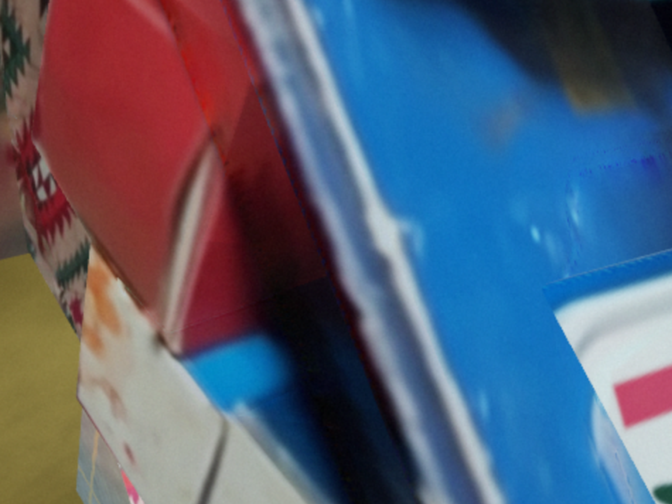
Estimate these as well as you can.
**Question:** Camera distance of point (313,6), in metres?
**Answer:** 0.087 m, roughly.

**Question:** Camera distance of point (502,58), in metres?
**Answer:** 0.123 m, roughly.

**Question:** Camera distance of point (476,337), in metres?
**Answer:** 0.087 m, roughly.

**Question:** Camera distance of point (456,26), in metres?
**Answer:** 0.114 m, roughly.

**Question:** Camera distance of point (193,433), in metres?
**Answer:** 0.146 m, roughly.

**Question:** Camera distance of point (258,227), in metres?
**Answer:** 0.137 m, roughly.

